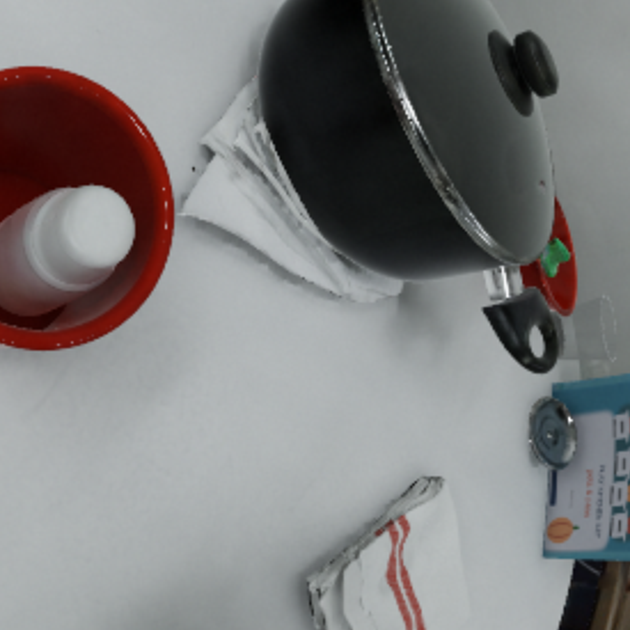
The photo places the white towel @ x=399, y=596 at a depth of 13.2 inches.
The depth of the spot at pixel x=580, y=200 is 33.5 inches.
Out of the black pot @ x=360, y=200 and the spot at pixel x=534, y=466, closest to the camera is the black pot @ x=360, y=200.
